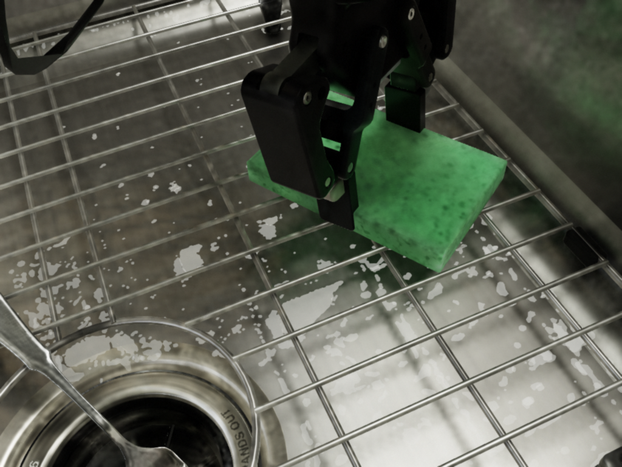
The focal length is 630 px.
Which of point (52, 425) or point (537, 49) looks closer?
point (52, 425)

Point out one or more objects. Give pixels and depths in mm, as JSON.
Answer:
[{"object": "fork", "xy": [13, 328], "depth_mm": 295}, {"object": "green sponge", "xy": [403, 214], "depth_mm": 314}, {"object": "wire grid", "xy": [578, 239], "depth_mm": 323}]

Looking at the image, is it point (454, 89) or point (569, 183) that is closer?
point (569, 183)

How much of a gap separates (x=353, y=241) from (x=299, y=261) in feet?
0.108

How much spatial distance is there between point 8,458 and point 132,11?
335 millimetres

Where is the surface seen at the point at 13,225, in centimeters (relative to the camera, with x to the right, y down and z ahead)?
(-17.9, -0.5, 38.3)

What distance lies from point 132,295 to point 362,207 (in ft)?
0.397

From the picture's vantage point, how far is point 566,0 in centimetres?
30.3

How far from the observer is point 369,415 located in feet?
0.982

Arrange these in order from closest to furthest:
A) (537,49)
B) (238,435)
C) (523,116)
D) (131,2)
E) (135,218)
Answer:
(238,435) < (537,49) < (523,116) < (135,218) < (131,2)

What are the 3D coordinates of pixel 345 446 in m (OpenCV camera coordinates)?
(0.014, 0.087, 0.259)

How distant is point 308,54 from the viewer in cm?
24.9

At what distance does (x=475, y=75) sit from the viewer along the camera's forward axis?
0.386 metres

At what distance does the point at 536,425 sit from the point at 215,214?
214 mm

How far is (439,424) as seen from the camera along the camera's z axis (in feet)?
0.964

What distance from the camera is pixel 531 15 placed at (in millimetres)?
328

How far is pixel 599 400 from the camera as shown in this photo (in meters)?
0.292

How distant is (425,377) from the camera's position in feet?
1.012
